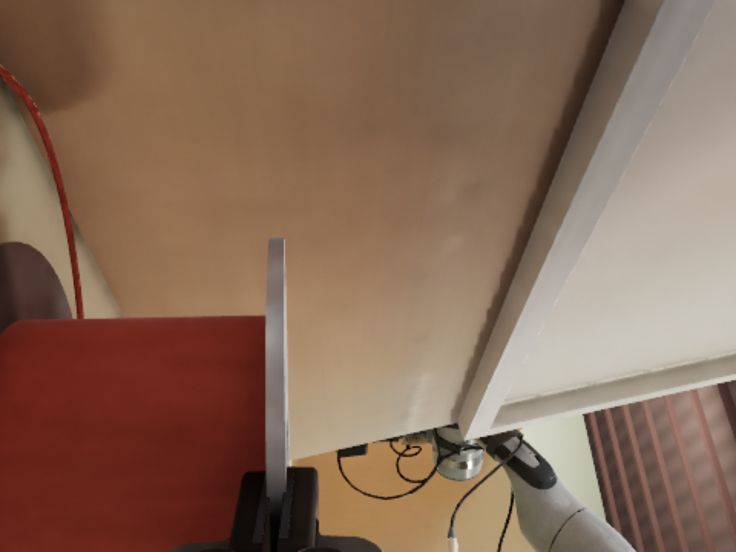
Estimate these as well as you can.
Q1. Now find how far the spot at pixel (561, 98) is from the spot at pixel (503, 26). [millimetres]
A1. 59 millimetres

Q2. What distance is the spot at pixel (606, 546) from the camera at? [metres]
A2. 1.102 metres

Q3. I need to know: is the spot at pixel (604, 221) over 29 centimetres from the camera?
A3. yes

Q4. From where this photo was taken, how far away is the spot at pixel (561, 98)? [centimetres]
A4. 31.4 centimetres

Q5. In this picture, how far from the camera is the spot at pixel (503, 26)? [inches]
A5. 10.6 inches

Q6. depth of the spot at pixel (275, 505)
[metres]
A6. 0.143 metres

